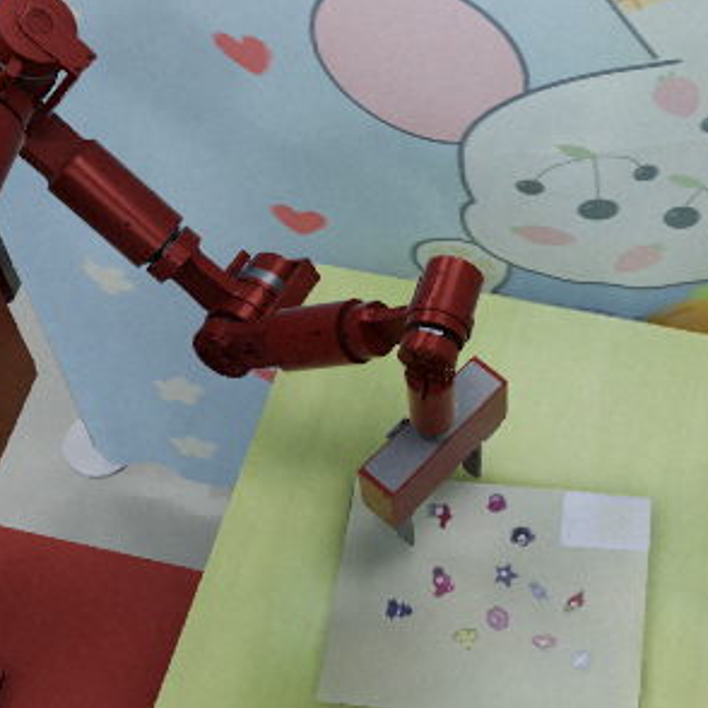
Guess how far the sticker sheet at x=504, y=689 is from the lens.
It's 1.51 metres away.
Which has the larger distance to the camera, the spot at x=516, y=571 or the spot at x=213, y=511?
Probably the spot at x=213, y=511.
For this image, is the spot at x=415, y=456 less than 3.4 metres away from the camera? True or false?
True
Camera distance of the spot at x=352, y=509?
That's 1.61 metres.
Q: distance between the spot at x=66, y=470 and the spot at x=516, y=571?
approx 1.14 metres
